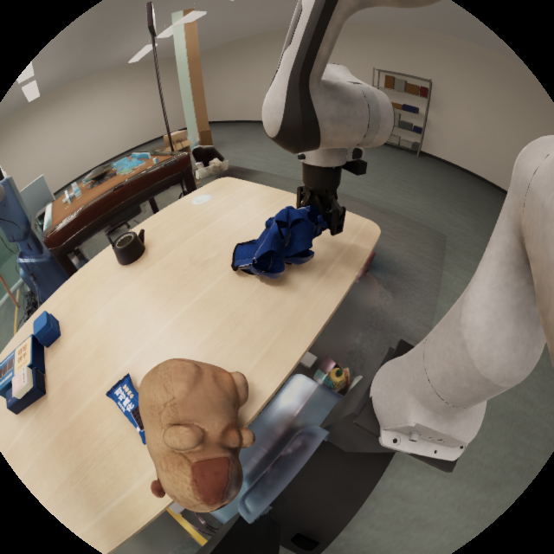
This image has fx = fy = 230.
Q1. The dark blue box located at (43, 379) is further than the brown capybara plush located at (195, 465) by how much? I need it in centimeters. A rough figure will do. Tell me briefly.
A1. The dark blue box located at (43, 379) sits 12 cm further back.

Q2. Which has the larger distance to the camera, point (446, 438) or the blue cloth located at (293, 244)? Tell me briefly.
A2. The blue cloth located at (293, 244) is further away.

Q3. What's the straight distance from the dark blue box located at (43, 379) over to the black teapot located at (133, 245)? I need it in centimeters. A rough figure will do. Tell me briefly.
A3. Just about 44 cm.

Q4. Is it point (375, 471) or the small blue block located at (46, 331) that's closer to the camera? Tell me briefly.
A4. The small blue block located at (46, 331) is closer to the camera.

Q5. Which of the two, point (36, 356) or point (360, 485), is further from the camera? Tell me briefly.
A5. Point (360, 485) is more distant.

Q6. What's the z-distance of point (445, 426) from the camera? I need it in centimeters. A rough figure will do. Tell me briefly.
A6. Its depth is about 18 cm.

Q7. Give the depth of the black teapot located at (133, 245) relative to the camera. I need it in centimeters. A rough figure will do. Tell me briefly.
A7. Looks like 52 cm.

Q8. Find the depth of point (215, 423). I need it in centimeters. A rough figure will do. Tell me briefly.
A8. Its depth is about 21 cm.

